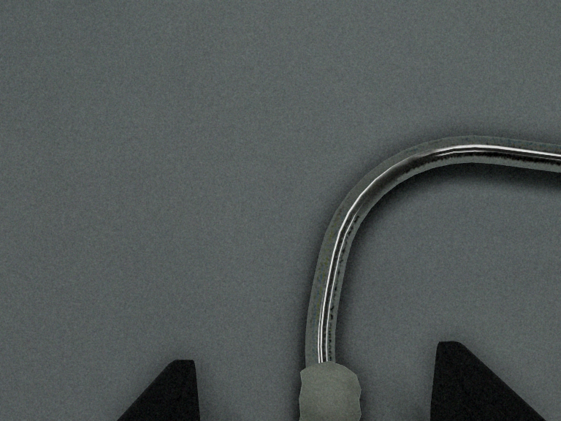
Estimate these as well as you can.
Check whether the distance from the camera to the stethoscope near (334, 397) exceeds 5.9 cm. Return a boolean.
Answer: True
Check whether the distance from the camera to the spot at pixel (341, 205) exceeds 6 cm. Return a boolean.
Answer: True
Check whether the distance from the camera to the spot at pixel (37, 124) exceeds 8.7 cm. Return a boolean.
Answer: True
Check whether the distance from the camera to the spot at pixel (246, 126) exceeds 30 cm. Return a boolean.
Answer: False
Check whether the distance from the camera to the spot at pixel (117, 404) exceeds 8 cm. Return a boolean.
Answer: True
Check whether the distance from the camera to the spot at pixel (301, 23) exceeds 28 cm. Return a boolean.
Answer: False
